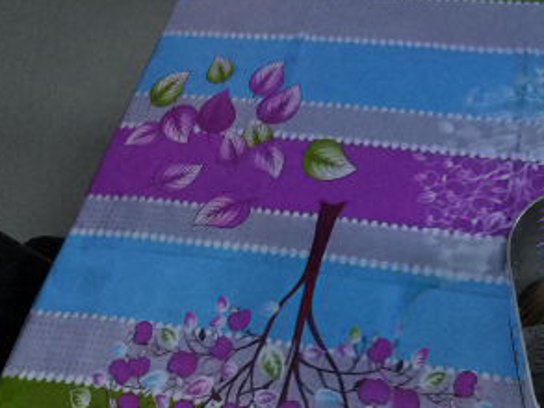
From the viewpoint of this photo, the surface at (x=199, y=345) is 54.5 cm away.
The estimated depth of the surface at (x=340, y=108) from the camera is 60.9 cm.
The surface at (x=151, y=123) is at a depth of 67.3 cm.
The surface at (x=531, y=225) has a depth from the camera of 38.2 cm.
The straight-line distance between the surface at (x=531, y=225) and the surface at (x=199, y=345) is 29.0 cm.
Straight-line distance, the surface at (x=12, y=362) to the surface at (x=340, y=108): 35.3 cm.
From where the picture was taken, the surface at (x=12, y=362) is about 59.7 cm away.
